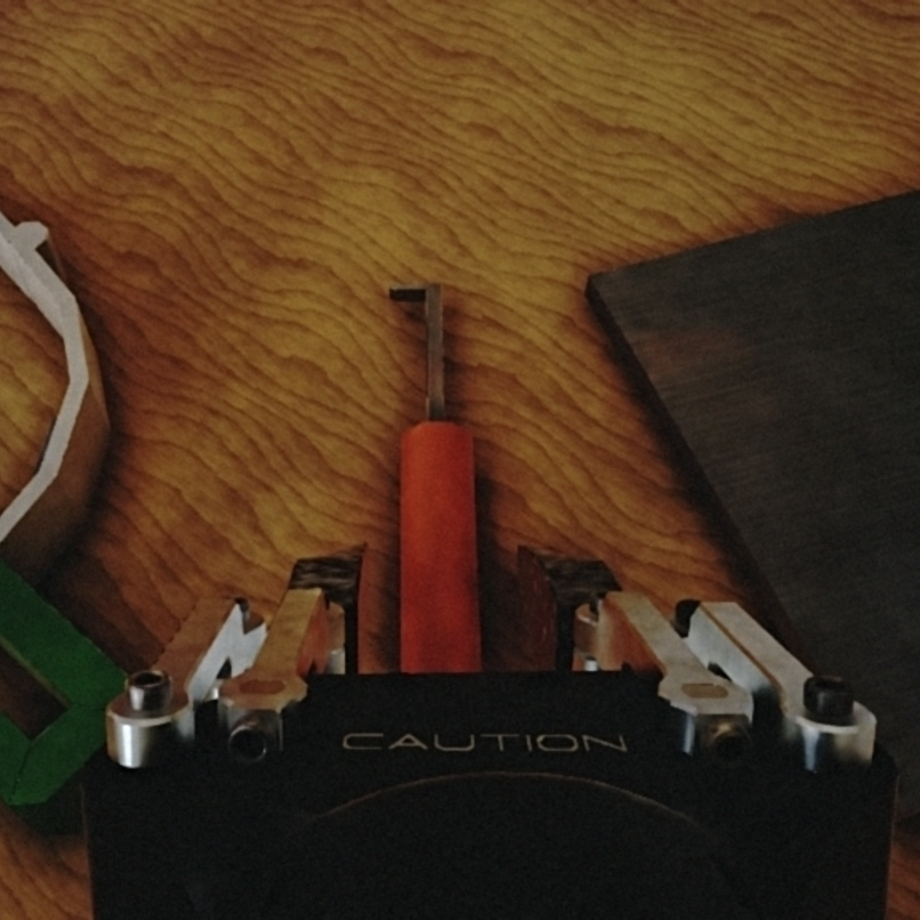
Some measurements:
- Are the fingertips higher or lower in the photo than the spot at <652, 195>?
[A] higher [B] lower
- B
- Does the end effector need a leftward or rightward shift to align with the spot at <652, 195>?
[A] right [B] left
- A
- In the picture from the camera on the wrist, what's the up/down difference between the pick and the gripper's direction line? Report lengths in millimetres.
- 14 millimetres up
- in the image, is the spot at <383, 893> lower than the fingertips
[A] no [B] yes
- B
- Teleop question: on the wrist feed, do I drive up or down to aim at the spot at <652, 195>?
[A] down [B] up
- B
